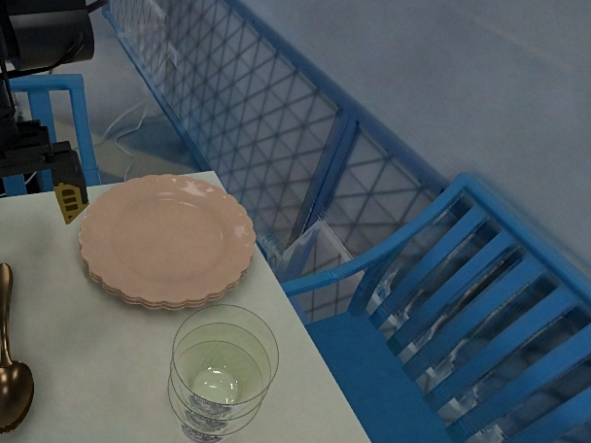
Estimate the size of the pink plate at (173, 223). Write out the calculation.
Physical span ≈ 22.0 cm
Opposite edges: (78, 234), (253, 242)
Span in the image = √((253 − 78)² + (242 − 234)²) = 175 px
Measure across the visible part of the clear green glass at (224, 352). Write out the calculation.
Physical span ≈ 8.7 cm
Opposite edges: (208, 306), (243, 406)
Span in the image = √((243 − 208)² + (406 − 306)²) = 106 px
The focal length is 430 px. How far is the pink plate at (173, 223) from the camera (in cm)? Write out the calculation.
Depth = focal length × physical span ÷ span in the image = 430 × 22.0 ÷ 175 = 54.1 cm
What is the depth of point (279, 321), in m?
0.534
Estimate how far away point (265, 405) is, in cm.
45.3
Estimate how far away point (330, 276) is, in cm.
80.4
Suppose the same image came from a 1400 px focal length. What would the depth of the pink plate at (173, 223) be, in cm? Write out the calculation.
Depth = focal length × physical span ÷ span in the image = 1400 × 22.0 ÷ 175 = 176.0 cm
